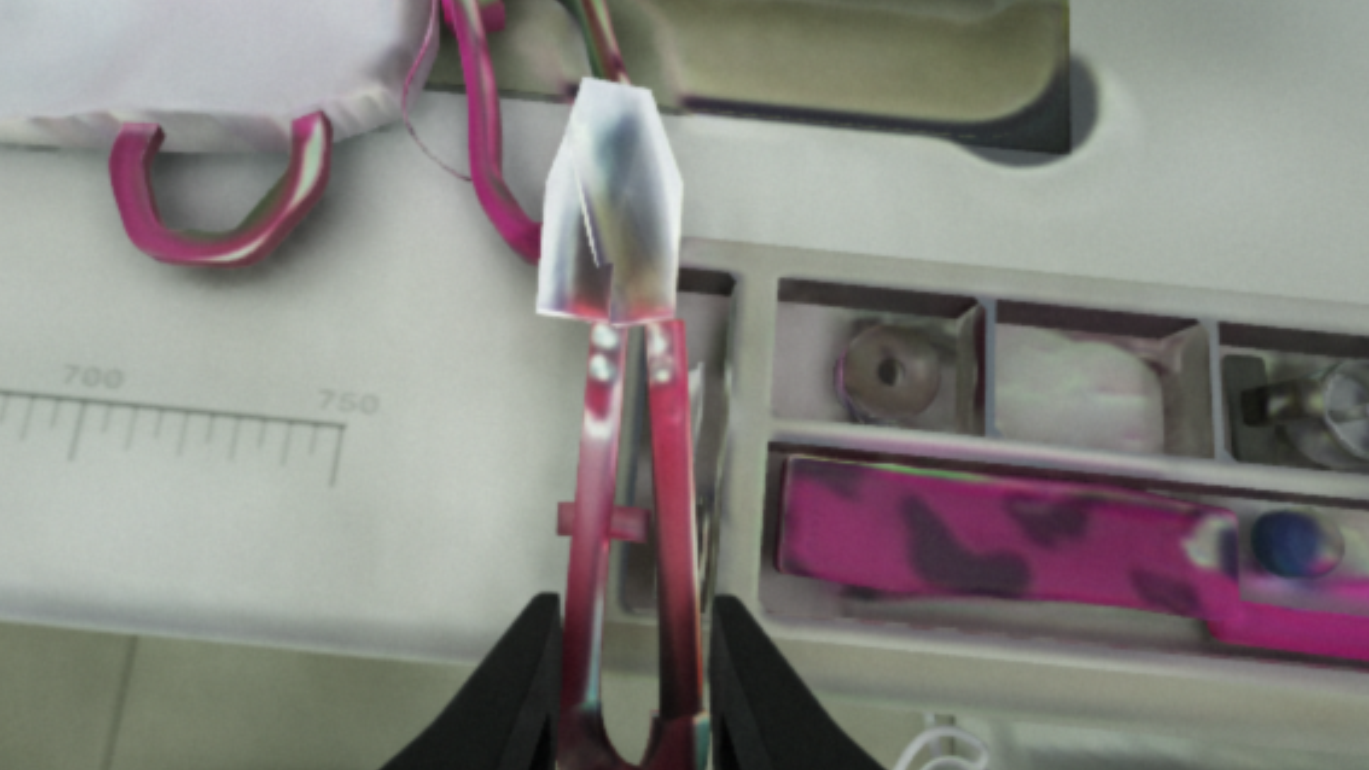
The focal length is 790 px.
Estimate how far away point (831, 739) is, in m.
0.069
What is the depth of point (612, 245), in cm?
12.0
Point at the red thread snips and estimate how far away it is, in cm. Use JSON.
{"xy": [592, 218], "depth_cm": 12.1}
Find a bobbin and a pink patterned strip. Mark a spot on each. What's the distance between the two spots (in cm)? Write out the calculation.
Bobbin: pixel (892, 404), depth ≈ 16.4 cm
Pink patterned strip: pixel (1068, 527), depth ≈ 16.1 cm
Offset across the image ≈ 4.3 cm
Depth offset = 16.4 - 16.1 = 0.3 cm
Straight-line distance = √(offset across the image² + depth offset²) = √(4.3² + 0.3²) = 4.3 cm
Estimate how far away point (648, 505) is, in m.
0.168
